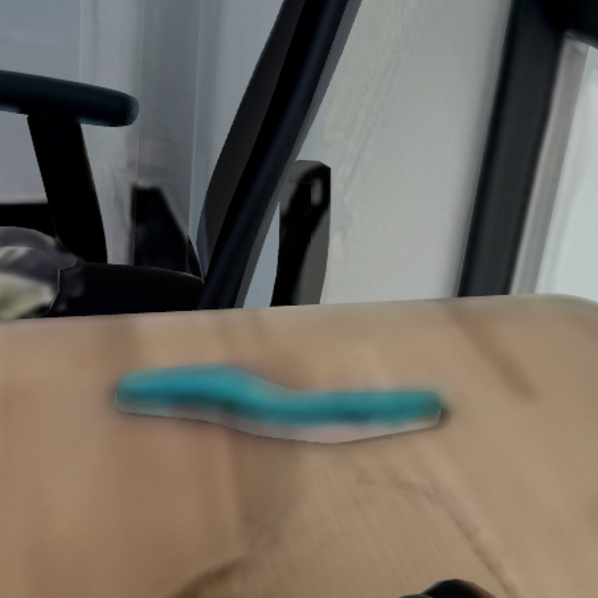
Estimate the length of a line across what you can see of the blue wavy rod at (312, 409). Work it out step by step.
Physical span ≈ 17.1 cm
Edge pixels: (119, 384), (433, 425)
Span in the image = √((433 − 119)² + (425 − 384)²) = 317 px
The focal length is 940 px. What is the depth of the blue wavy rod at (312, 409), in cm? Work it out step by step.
Distance from the camera = focal length × physical span / span in the image = 940 × 17.1 / 317 = 50.7 cm
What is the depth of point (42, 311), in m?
1.035
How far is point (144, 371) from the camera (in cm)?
51.8
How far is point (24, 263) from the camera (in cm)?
110.1
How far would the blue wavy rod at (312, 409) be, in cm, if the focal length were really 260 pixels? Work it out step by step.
Distance from the camera = focal length × physical span / span in the image = 260 × 17.1 / 317 = 14.0 cm
